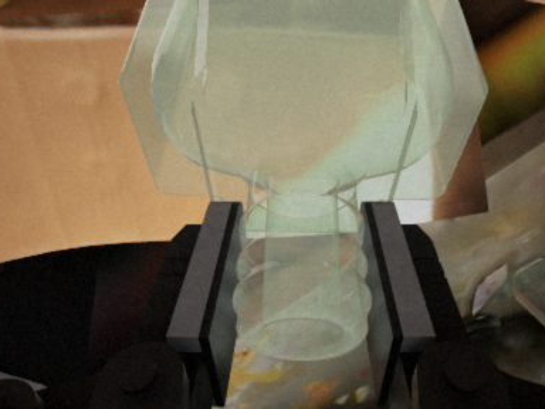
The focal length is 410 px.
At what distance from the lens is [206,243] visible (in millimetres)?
81

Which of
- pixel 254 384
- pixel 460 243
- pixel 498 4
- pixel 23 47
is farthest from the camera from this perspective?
pixel 498 4

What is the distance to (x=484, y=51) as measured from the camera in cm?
103.9

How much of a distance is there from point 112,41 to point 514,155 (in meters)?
0.425

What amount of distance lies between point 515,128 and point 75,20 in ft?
1.545

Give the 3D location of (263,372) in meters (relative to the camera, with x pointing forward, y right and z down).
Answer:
(0.530, -0.011, 0.214)

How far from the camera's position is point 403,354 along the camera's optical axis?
0.212ft

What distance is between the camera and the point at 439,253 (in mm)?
502

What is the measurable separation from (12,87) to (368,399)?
1.999 feet

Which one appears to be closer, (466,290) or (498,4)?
(466,290)

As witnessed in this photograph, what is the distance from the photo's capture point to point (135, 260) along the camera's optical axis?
110.1 cm

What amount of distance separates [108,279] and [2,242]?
83.7 centimetres

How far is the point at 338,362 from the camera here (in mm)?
564

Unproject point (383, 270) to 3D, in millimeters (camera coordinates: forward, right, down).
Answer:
(73, 20, 12)

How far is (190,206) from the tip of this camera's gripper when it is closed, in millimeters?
240

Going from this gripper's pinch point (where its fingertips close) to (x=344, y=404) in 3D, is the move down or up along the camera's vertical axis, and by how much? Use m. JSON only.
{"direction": "down", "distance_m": 0.293}

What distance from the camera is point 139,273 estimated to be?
44.14 inches

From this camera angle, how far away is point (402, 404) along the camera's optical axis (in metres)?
0.064

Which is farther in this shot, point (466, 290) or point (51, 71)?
point (466, 290)

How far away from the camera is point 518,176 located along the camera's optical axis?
1.534ft

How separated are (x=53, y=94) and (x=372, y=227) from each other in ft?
0.922

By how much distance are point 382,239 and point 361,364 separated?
1.829ft

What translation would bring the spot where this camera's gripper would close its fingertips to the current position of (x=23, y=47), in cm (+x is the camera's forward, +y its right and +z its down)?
(18.9, -16.9, -11.3)

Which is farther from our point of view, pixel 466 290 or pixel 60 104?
pixel 466 290

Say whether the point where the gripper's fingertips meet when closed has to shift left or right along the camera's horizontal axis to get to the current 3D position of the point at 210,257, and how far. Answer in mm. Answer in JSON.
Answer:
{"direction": "left", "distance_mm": 18}

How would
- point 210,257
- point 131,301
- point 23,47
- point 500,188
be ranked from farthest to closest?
point 131,301, point 500,188, point 23,47, point 210,257

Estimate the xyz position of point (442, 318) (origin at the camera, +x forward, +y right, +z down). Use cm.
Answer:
(6.9, 2.9, 2.0)
